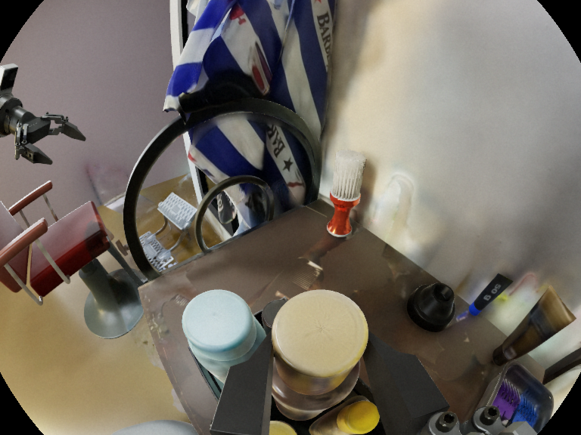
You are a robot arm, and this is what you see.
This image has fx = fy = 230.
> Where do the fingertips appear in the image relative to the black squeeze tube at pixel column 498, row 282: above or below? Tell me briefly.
In the image, the fingertips are below the black squeeze tube at pixel column 498, row 282.
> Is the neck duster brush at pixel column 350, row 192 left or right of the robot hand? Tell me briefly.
Should be right.
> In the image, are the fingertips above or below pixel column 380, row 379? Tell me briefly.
In the image, the fingertips are above pixel column 380, row 379.
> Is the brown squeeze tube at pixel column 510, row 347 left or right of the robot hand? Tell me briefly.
Should be right.
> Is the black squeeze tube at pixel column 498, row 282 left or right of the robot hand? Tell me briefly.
Should be right.
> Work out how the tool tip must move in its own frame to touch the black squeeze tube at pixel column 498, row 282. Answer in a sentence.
Move 285 mm to the right, 56 mm down and 117 mm forward.
